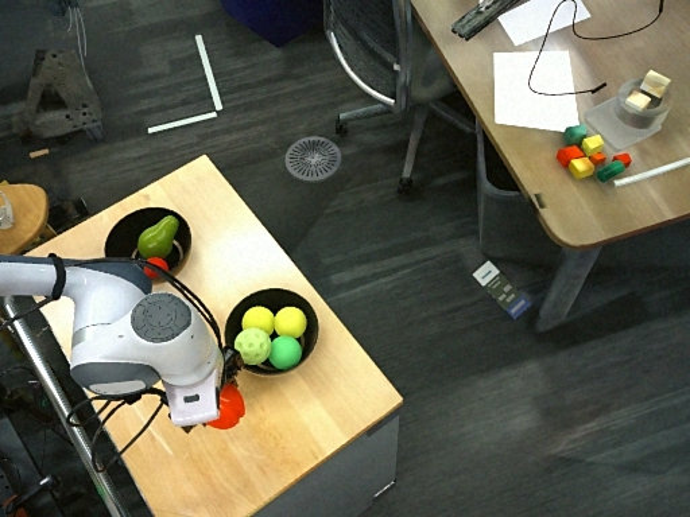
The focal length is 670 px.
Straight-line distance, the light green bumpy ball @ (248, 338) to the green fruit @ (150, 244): 0.30 meters.
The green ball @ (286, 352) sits 1.18 meters from the camera.
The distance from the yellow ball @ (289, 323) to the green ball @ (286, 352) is 0.05 meters.
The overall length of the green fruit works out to 0.10 meters.
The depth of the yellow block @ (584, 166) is 1.60 meters.
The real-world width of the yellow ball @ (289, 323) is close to 0.06 meters.
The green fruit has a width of 0.06 meters.
